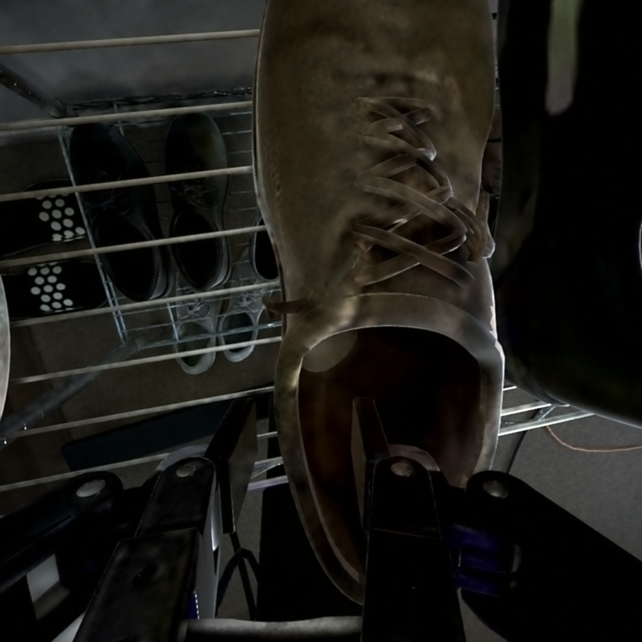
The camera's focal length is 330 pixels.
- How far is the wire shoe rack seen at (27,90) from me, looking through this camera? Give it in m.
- The camera is 0.431 m from the wire shoe rack seen at (27,90).
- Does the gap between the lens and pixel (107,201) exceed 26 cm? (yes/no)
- Yes.
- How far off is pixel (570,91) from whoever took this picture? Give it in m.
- The camera is 0.142 m from pixel (570,91).
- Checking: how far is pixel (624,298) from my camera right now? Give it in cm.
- That's 13.0 cm.
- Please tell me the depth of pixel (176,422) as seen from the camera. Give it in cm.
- Its depth is about 74.1 cm.
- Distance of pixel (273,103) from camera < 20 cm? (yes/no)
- Yes.
